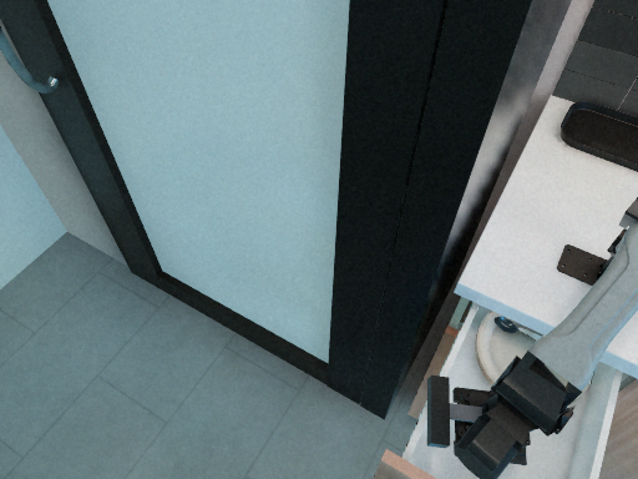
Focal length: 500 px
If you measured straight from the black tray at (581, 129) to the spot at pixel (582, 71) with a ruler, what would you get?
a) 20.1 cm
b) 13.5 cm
b

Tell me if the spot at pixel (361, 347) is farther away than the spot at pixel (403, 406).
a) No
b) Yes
a

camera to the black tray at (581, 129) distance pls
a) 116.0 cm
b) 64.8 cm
a

